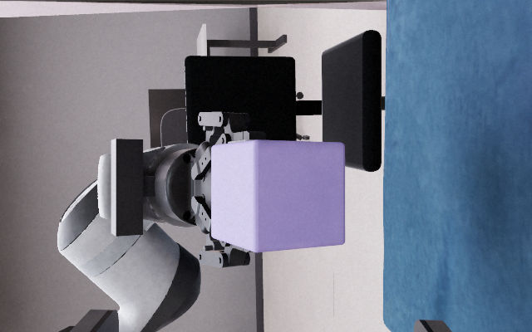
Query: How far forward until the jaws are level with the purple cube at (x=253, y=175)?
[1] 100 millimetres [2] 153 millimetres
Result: [2] 153 millimetres
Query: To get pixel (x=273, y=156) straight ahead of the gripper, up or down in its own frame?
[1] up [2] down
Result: [1] up
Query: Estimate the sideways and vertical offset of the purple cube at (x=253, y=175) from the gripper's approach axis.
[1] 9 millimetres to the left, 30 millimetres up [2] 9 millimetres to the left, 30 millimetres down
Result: [1] 9 millimetres to the left, 30 millimetres up
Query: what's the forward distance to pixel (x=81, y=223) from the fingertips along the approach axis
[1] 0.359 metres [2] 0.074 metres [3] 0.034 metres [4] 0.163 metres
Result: [1] 0.359 metres
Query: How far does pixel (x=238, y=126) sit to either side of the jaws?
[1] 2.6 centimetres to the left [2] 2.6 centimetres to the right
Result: [1] 2.6 centimetres to the left
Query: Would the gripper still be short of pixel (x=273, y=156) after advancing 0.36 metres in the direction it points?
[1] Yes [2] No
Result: [2] No
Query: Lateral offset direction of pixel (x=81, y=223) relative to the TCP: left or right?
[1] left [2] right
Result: [1] left
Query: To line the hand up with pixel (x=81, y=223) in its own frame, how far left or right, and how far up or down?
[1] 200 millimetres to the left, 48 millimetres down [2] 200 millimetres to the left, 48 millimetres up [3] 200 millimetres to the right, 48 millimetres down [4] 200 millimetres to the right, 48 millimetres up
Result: [1] 200 millimetres to the left, 48 millimetres down
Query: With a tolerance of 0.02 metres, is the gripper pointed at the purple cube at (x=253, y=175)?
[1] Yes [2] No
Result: [2] No
